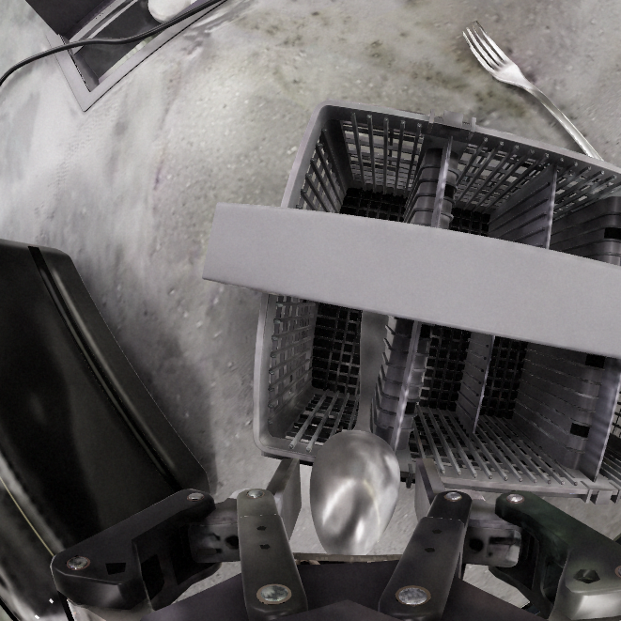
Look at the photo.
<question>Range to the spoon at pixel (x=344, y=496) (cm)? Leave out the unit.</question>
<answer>14.5</answer>
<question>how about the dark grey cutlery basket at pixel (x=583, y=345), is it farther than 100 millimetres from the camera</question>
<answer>No</answer>
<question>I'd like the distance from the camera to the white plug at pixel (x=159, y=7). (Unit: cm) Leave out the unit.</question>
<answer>30.8</answer>
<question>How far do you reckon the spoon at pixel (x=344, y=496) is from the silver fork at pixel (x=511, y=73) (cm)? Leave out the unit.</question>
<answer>30.3</answer>
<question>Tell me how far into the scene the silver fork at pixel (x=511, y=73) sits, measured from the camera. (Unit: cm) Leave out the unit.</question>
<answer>26.2</answer>
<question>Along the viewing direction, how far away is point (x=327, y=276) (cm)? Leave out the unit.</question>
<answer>7.4</answer>
